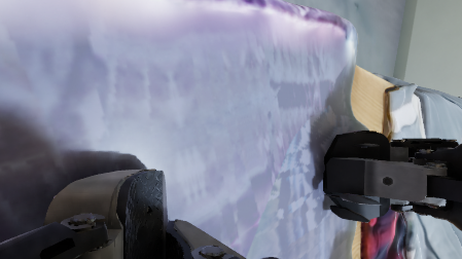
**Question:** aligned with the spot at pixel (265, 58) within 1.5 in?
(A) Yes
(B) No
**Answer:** B

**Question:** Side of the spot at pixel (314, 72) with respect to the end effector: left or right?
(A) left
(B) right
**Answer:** B

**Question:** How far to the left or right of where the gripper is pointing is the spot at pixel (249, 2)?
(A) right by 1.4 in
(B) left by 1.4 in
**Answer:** A

